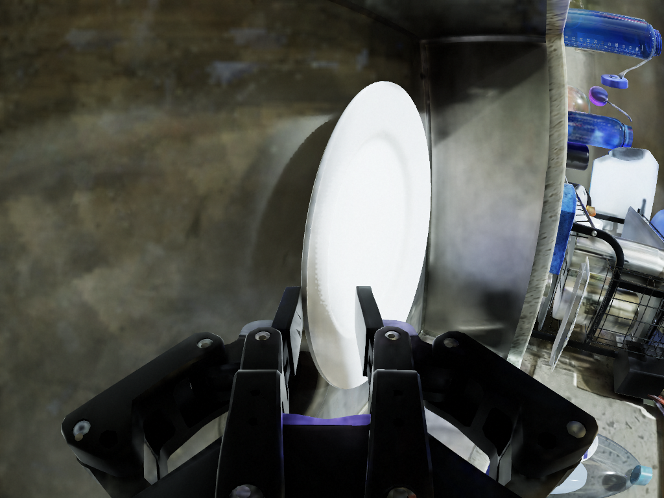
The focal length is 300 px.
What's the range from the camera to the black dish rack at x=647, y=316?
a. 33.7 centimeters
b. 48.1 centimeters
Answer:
a
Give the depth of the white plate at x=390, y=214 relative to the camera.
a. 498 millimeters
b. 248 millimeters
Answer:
b
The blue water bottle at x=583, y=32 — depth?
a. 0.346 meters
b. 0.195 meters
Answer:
a
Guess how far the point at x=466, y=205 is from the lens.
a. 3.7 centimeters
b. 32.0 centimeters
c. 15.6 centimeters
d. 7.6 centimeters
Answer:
b
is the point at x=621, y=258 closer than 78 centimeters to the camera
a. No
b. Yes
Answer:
b
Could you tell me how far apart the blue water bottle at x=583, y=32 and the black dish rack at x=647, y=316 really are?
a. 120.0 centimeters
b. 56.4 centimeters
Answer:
b
